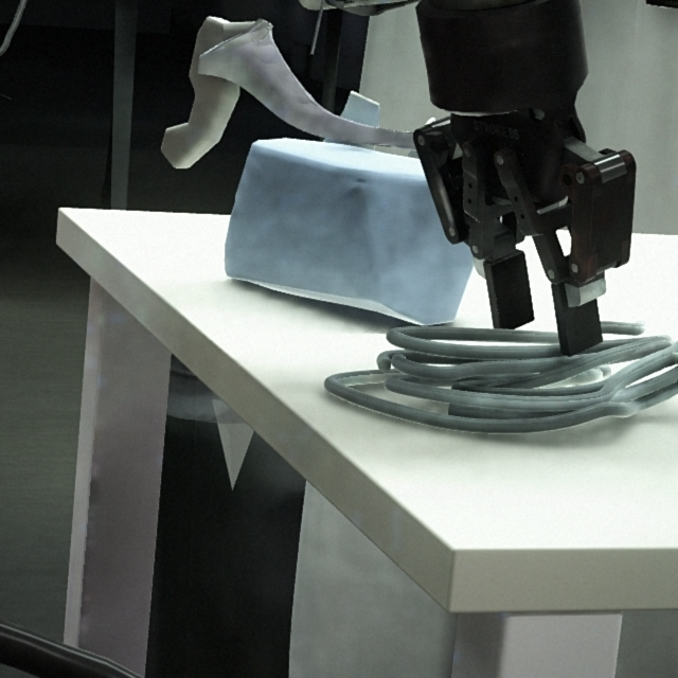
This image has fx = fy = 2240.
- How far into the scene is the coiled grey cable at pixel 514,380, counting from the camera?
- Somewhere near 3.5 ft.
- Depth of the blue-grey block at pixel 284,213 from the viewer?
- I'd say 4.2 ft.
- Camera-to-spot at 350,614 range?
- I'd estimate 6.6 ft.
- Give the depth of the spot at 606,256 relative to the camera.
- About 3.4 ft.
